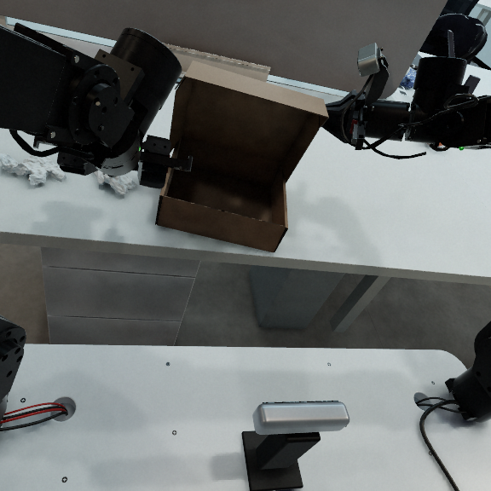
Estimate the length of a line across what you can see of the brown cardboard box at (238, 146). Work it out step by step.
Real size: about 24.7 cm
Edges: (211, 238), (258, 80)
Apparent size = sqrt((258 - 211)^2 + (238 - 80)^2) = 165 px
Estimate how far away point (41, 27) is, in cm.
102.9
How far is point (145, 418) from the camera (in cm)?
43.5
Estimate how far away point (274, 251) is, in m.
0.666
